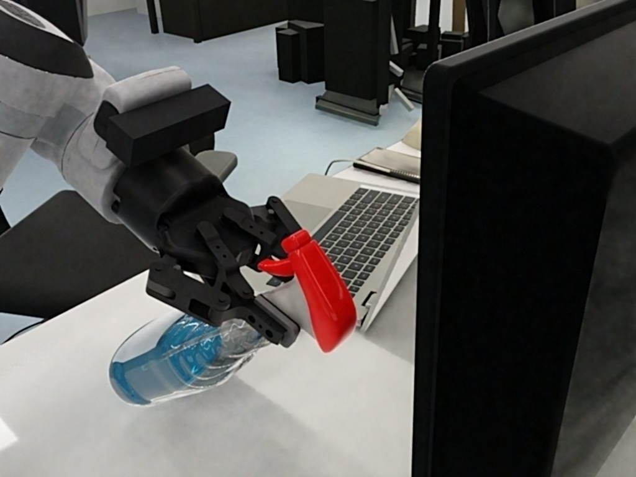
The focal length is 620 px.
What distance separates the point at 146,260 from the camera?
134.3cm

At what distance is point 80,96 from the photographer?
0.460 metres

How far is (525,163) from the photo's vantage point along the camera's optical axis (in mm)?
248

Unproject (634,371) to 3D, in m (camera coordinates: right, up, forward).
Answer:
(0.219, -0.092, 0.432)

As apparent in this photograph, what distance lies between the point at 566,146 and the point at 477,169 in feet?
0.114

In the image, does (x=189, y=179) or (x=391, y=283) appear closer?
(x=189, y=179)

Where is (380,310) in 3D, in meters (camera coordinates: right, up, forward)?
(0.071, -0.082, 0.707)

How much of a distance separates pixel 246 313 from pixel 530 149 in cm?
24.2

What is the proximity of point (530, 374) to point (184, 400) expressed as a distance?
0.381 metres

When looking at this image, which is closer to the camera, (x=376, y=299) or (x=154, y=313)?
(x=376, y=299)

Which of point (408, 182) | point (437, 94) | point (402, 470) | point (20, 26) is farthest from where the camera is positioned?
point (408, 182)

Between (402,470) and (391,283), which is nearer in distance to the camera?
(402,470)

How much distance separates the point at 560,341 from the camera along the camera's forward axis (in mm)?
292

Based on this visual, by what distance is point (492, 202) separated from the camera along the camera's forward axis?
0.258 m

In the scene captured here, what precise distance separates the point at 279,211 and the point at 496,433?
24.2cm

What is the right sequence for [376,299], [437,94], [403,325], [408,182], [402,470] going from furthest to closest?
1. [408,182]
2. [403,325]
3. [376,299]
4. [402,470]
5. [437,94]

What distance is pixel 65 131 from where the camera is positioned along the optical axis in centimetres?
46.2

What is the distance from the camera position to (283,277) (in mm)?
473

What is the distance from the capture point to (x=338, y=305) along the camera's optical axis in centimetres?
40.7

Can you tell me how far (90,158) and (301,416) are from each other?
0.964 ft

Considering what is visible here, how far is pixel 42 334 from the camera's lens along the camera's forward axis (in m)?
0.685

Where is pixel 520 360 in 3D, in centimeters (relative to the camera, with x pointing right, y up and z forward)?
(9.7, -5.9, 30.0)

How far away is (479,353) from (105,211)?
30.3cm
